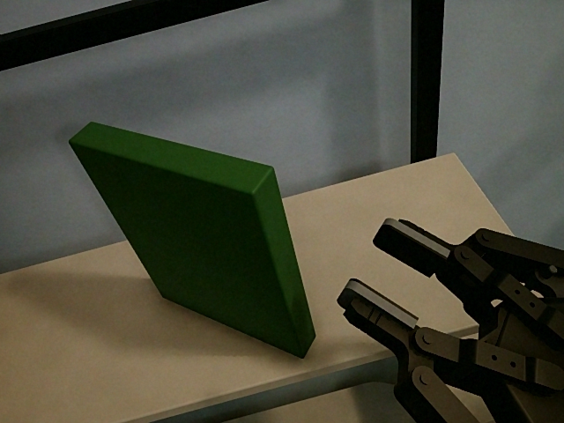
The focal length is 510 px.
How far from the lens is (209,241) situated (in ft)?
1.059

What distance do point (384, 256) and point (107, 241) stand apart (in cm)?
32.0

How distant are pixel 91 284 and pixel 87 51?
211 millimetres

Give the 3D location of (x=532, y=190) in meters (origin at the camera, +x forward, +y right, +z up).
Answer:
(0.661, 0.328, 0.027)

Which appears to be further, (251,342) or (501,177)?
(501,177)

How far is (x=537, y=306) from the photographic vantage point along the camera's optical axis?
250 millimetres

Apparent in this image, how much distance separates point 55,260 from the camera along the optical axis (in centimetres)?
50.9

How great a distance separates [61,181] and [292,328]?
29.8cm

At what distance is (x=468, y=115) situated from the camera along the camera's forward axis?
552 mm

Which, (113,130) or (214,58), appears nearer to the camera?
(113,130)

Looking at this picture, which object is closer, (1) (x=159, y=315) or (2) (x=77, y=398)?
(2) (x=77, y=398)

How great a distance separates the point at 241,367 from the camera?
391 mm

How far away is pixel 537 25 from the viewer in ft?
1.610

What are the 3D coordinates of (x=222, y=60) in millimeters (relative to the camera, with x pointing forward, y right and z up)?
(453, -53, 136)

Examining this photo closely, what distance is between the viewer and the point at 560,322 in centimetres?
24.4

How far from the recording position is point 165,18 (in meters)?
0.371

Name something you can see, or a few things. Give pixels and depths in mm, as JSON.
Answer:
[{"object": "green book", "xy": [247, 262], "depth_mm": 317}]

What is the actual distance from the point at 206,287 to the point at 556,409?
239mm
